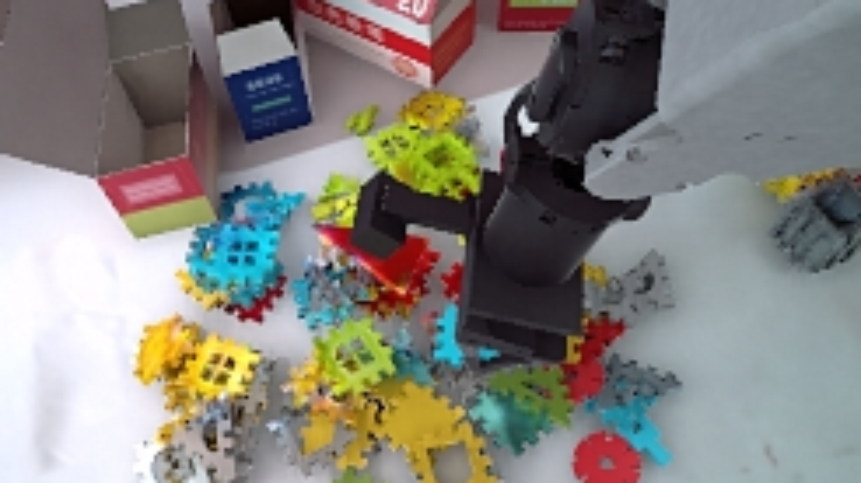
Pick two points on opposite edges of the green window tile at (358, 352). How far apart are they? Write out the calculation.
Physical size ≈ 5.2 cm
Opposite edges: (323, 374), (384, 337)
Apparent size = √((384 - 323)² + (374 - 337)²) = 71 px
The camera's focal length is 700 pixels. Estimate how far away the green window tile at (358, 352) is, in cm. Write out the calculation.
Depth = focal length × physical size / apparent size = 700 × 5.2 / 71 = 51.3 cm
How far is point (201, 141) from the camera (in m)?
0.597
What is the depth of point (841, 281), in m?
0.520
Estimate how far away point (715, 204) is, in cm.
56.5
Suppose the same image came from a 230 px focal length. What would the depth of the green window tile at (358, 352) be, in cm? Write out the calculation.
Depth = focal length × physical size / apparent size = 230 × 5.2 / 71 = 16.8 cm
